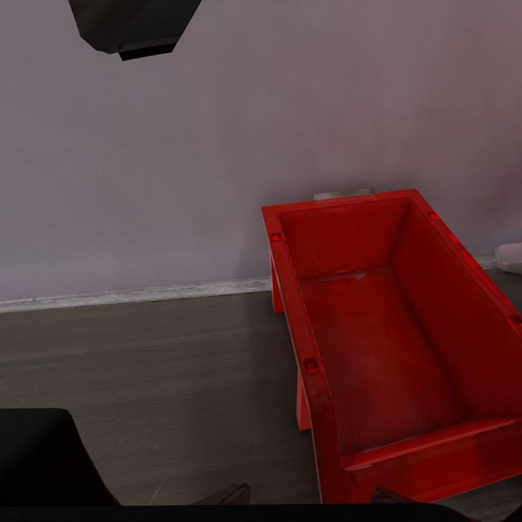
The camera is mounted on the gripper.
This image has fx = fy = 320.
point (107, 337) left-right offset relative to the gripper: Left by 15 cm
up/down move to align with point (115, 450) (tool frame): Down by 5 cm
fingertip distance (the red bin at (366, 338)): 13 cm
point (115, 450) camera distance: 19 cm
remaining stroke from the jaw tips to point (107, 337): 12 cm
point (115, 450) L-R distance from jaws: Left by 11 cm
